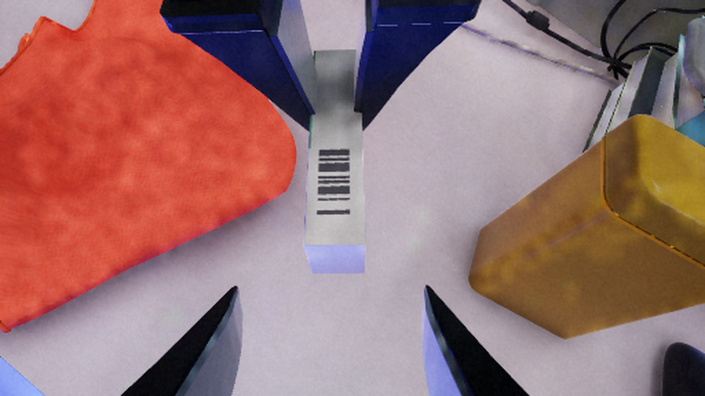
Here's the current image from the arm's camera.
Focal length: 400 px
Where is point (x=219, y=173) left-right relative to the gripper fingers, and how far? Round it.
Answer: Left 7 cm.
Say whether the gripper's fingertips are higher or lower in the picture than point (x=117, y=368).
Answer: Higher.
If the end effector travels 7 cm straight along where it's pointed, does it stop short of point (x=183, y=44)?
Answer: Yes.
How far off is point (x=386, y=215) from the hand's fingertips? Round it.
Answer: 17 cm.
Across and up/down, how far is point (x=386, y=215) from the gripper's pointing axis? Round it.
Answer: Right 3 cm and down 7 cm.
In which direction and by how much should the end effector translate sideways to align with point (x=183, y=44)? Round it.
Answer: Left 10 cm.
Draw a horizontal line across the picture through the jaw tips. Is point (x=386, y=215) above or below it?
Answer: Above.
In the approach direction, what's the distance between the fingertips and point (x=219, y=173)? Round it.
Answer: 12 cm.
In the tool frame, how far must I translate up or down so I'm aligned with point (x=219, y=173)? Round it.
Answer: Down 2 cm.
